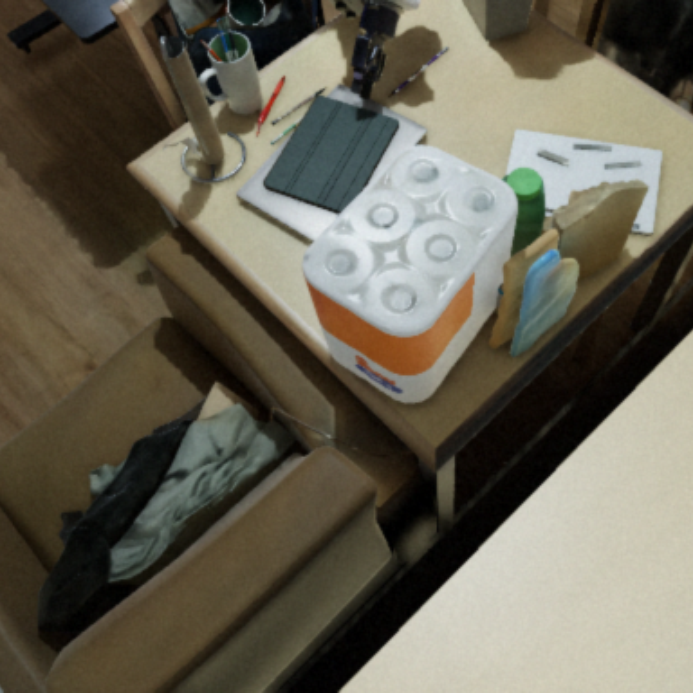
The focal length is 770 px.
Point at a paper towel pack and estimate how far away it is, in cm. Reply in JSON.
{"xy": [410, 287], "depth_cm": 110.5}
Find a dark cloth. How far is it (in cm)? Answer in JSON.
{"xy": [125, 498], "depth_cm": 146.1}
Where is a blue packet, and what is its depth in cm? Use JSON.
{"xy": [554, 278], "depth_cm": 122.6}
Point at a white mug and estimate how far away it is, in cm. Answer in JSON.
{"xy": [248, 91], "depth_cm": 157.7}
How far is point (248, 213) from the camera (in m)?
1.530
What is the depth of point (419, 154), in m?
1.214
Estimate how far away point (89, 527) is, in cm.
146.5
